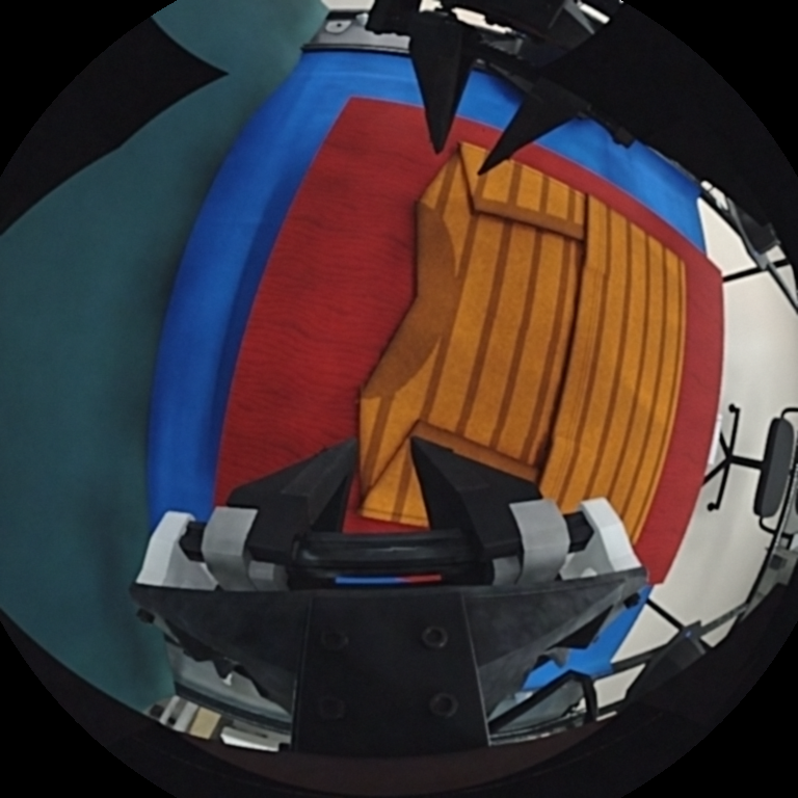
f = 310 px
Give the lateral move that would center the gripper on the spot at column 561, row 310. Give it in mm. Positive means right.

+131

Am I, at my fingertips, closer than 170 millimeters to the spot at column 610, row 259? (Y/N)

N.

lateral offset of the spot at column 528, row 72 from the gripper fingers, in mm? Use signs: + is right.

+71

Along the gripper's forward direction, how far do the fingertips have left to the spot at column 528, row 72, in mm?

8

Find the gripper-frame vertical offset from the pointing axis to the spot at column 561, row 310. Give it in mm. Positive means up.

+61

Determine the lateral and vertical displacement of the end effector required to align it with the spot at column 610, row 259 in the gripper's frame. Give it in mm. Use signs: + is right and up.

(+185, +107)

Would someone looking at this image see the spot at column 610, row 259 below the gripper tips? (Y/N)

N.

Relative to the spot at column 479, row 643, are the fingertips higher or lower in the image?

Higher.

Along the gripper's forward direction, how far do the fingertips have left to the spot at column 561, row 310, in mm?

71

